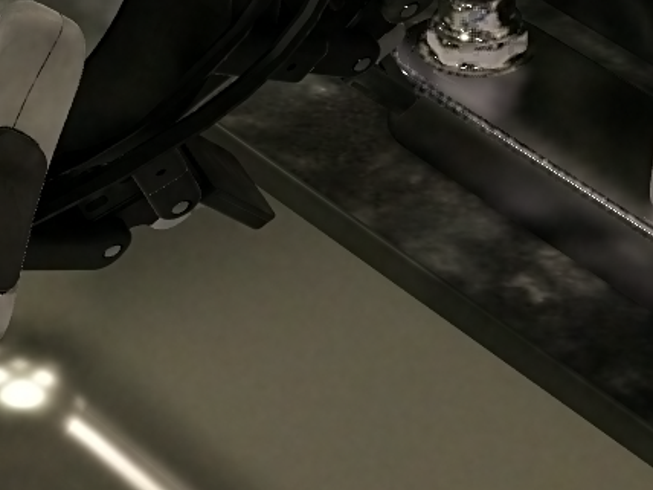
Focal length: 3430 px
| which farther the spot at (456, 84) vs the spot at (304, 9) | spot at (456, 84) |
| Euclidean distance the spot at (392, 388) to the spot at (86, 25) (cm) | 31.2 |
| the spot at (392, 388) depth (cm) | 96.4 |
| the spot at (214, 309) camera range (cm) | 103.6 |
| distance the spot at (119, 353) to the spot at (456, 84) (cm) | 18.9 |
| viewer distance to the spot at (119, 353) (cm) | 110.0 |
| farther from lens, the spot at (86, 25) or the spot at (632, 243) | spot at (632, 243) |
| spatial distance the spot at (304, 9) to the spot at (214, 309) (cm) | 30.8 |
